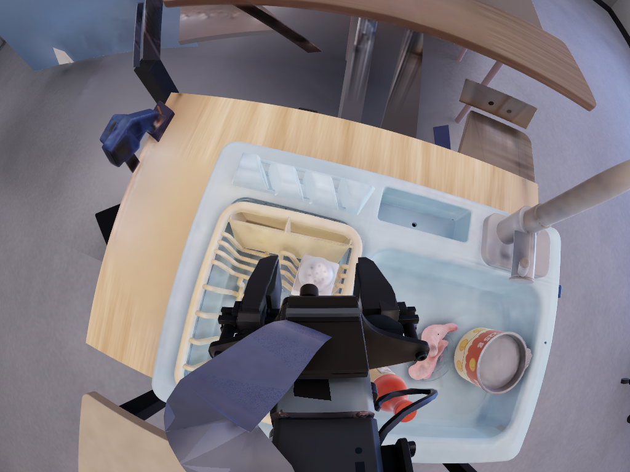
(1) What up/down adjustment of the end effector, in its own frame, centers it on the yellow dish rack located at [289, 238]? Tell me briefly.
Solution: Move the gripper 1.9 centimeters down.
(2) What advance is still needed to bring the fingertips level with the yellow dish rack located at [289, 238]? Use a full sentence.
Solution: The remaining forward travel before the fingers are even with the yellow dish rack located at [289, 238] is 7.8 centimeters.
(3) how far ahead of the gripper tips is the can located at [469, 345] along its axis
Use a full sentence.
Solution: Along the tool axis, the can located at [469, 345] sits beyond the tool tip by 2.9 centimeters.
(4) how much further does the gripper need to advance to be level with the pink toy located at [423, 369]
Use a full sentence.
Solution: In the pointing direction, the distance still to close between the jaws and the pink toy located at [423, 369] is 2.0 centimeters.
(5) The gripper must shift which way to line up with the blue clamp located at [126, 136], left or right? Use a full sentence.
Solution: Relative to the end effector, the blue clamp located at [126, 136] falls on the left.
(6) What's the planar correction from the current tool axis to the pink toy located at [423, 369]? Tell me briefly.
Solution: Go 10.9 centimeters right and 14.1 centimeters down.
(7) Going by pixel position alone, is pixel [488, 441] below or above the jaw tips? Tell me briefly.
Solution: In the image, pixel [488, 441] is below the jaw tips.
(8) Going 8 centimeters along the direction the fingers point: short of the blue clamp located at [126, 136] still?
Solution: Yep
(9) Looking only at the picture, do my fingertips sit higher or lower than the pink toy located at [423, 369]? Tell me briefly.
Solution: The fingertips are higher in the picture.
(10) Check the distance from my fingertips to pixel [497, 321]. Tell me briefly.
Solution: Pixel [497, 321] sits 25.5 centimeters from the gripper's fingertips.
